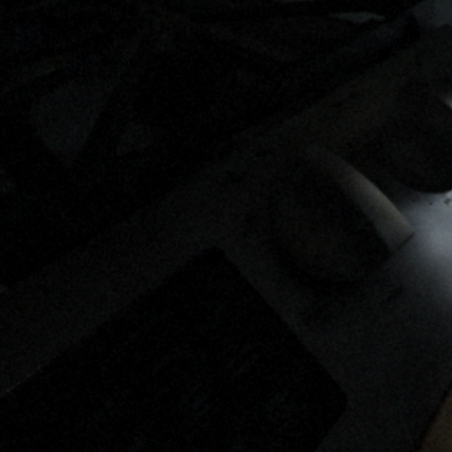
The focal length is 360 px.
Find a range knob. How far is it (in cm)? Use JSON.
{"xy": [330, 238], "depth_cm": 14.1}
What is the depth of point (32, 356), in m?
0.124
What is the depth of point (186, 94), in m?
0.273
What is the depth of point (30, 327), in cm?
12.8
